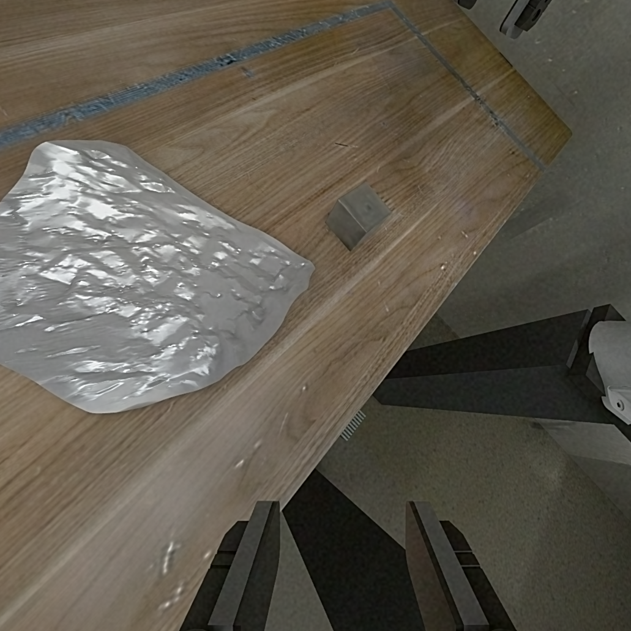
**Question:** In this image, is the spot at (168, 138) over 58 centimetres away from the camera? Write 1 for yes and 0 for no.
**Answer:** 0

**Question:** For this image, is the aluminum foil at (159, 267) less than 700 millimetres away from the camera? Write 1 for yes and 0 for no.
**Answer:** 1

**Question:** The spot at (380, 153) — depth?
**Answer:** roughly 44 centimetres

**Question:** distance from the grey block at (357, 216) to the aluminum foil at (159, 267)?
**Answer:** roughly 22 centimetres

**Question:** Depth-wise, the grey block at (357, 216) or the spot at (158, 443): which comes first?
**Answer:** the spot at (158, 443)

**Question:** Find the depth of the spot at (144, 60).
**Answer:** roughly 37 centimetres

